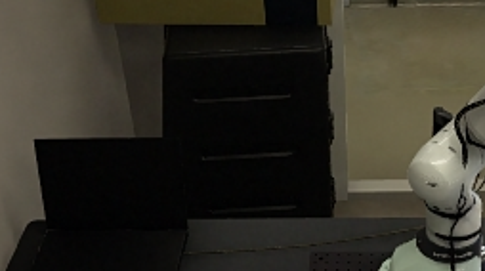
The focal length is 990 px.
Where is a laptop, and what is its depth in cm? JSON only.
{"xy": [123, 186], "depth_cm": 230.4}
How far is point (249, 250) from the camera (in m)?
2.289
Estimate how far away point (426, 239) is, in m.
2.017
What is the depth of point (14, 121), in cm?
246.3
